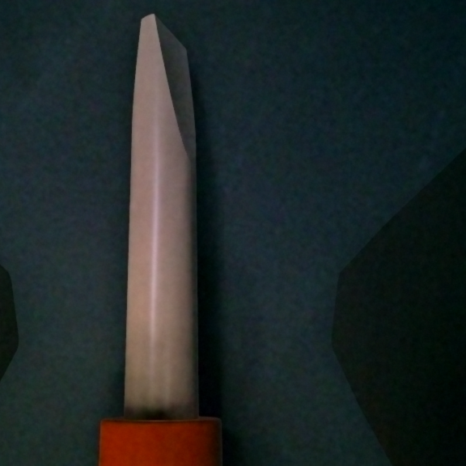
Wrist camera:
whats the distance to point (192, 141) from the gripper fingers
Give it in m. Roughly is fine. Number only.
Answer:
0.04
